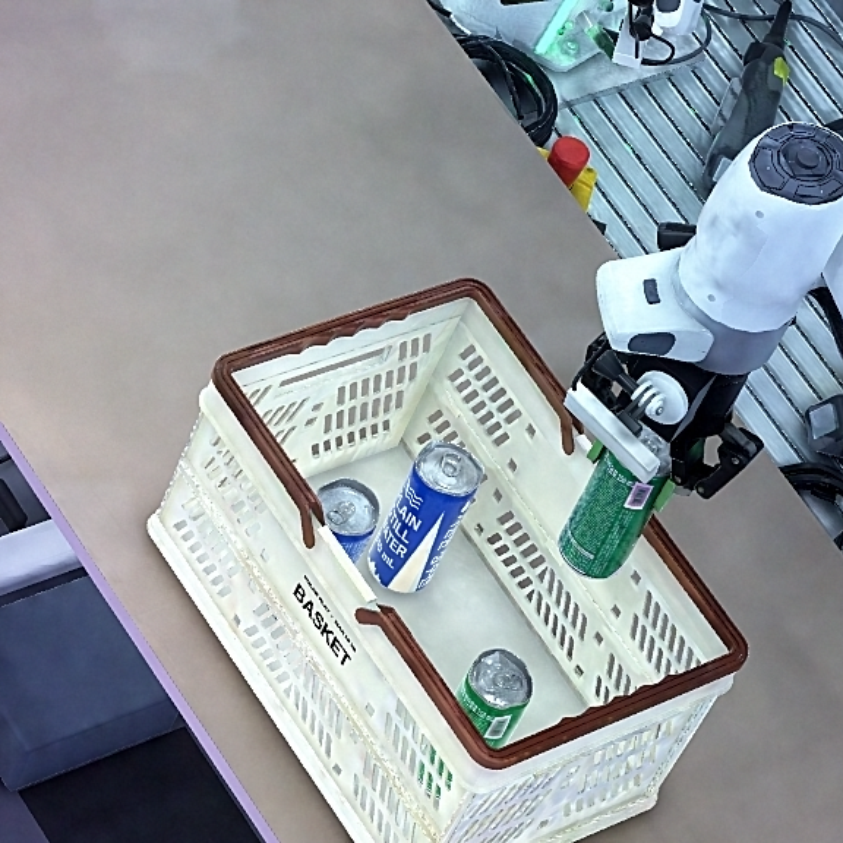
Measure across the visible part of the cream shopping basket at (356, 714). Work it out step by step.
Real size: about 44.9 cm
Opposite edges: (279, 335), (607, 826)
Size in the image = sqrt((607 - 279)^2 + (826 - 335)^2) = 590 px
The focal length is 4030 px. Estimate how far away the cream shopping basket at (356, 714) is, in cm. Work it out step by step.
Depth = focal length * real size / size in the image = 4030 * 44.9 / 590 = 306.7 cm
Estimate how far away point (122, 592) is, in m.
3.05
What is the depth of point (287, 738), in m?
3.01
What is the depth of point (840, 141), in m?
2.65
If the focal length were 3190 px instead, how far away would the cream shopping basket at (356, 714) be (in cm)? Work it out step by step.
Depth = focal length * real size / size in the image = 3190 * 44.9 / 590 = 242.8 cm
